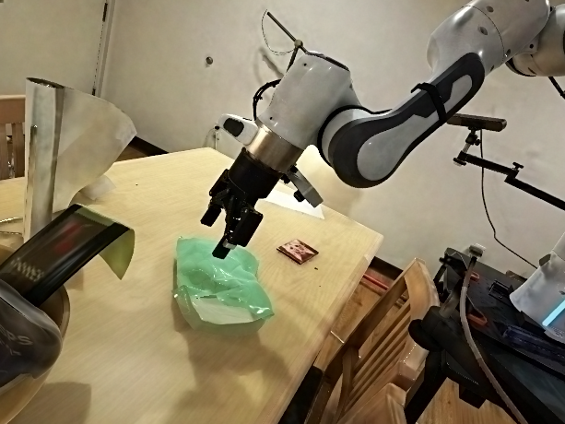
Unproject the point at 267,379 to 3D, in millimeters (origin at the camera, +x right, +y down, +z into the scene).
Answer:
(-22, 262, 609)

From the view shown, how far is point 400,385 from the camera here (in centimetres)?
56.0

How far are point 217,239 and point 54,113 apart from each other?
0.426 m

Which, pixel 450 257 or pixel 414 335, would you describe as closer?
pixel 414 335

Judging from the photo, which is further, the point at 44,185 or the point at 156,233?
the point at 156,233

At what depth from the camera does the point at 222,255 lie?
62.2cm

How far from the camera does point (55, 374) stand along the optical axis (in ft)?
1.679

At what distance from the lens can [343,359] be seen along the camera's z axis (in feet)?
3.515

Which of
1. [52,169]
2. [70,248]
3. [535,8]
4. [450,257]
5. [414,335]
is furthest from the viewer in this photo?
[450,257]

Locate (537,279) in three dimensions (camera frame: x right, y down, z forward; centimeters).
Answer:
(54.4, 14.4, 79.1)

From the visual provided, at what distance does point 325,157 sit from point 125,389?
16.60 inches

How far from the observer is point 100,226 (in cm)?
47.6

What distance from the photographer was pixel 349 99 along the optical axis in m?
0.581

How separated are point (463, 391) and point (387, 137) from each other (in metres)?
0.470

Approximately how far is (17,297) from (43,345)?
0.149ft

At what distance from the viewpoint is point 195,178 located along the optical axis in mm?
1206

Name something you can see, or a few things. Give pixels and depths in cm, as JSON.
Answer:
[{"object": "paper towel holder", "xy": [29, 184], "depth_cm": 61.8}, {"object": "snack packet", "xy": [88, 239], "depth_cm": 46.6}, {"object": "wooden chair", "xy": [6, 111], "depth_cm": 98.4}]

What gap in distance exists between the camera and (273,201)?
4.080ft
